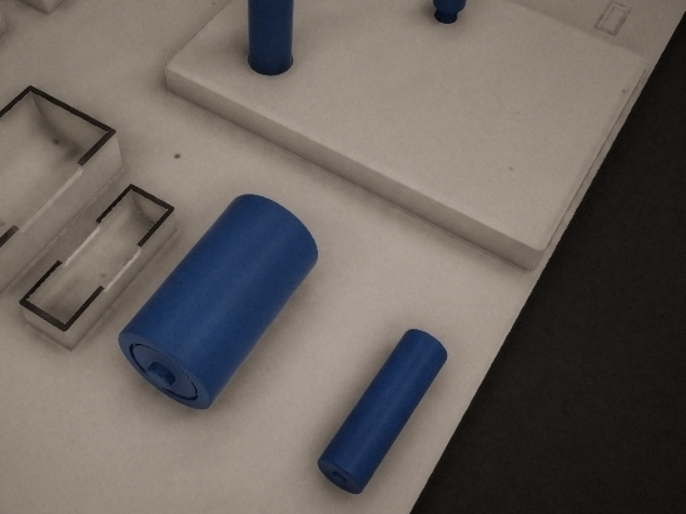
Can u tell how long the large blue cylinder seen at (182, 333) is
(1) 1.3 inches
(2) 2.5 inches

2

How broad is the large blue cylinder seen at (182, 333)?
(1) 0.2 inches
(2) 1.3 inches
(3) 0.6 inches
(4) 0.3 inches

2

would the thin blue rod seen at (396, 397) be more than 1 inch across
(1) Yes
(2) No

2

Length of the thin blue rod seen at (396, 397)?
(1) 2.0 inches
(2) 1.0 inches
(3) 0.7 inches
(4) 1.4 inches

1

